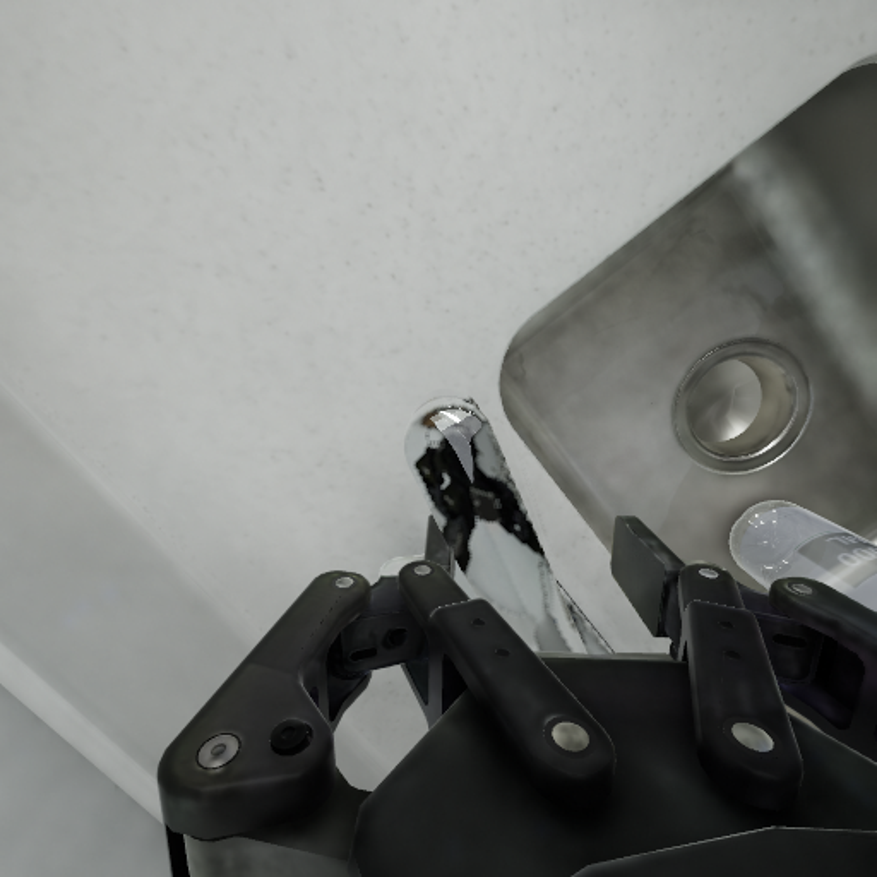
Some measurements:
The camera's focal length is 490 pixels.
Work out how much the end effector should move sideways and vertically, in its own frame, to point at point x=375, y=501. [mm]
left 67 mm, down 29 mm
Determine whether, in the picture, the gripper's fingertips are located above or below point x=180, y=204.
below
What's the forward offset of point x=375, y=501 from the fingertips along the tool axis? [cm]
11 cm
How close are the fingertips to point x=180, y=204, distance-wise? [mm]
232 mm
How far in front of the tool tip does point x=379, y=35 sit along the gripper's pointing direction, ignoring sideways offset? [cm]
11 cm
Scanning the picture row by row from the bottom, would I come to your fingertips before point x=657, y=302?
yep
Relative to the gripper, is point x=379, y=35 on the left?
yep
